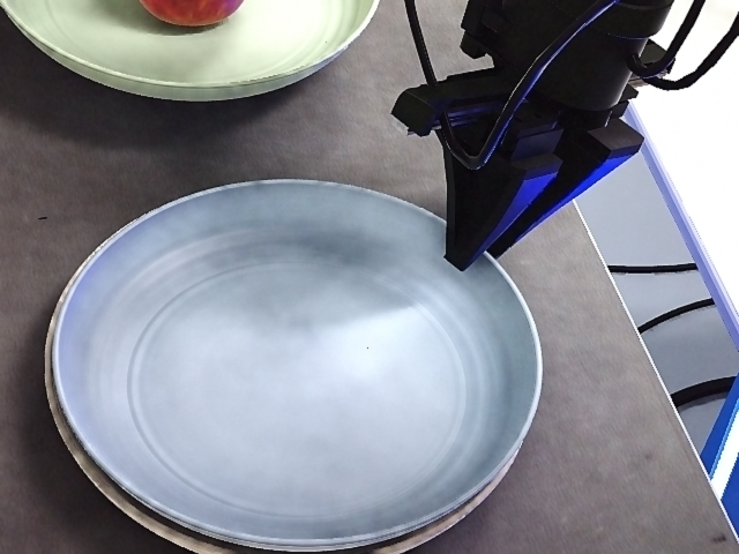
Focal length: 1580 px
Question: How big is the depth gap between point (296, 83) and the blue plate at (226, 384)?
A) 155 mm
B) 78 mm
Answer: A

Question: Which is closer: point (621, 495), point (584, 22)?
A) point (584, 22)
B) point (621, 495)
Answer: A

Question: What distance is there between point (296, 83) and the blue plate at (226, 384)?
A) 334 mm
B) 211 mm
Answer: B

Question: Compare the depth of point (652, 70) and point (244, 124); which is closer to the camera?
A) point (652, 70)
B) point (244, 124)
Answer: A

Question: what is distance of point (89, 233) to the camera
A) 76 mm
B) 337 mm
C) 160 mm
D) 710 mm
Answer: D

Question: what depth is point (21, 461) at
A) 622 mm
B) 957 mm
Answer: A

